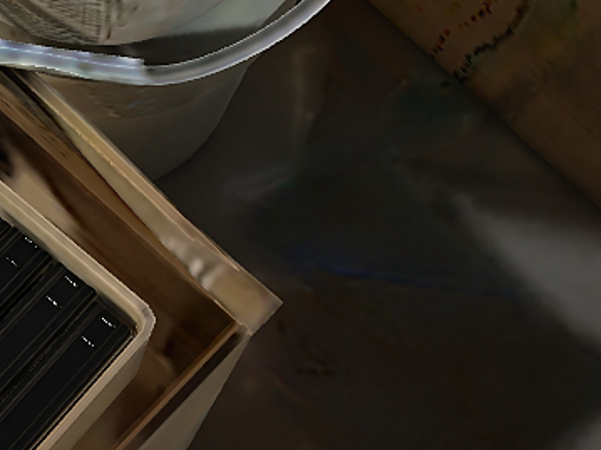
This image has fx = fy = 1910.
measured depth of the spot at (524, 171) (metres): 1.6
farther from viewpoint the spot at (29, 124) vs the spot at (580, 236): spot at (580, 236)
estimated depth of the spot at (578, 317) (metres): 1.6
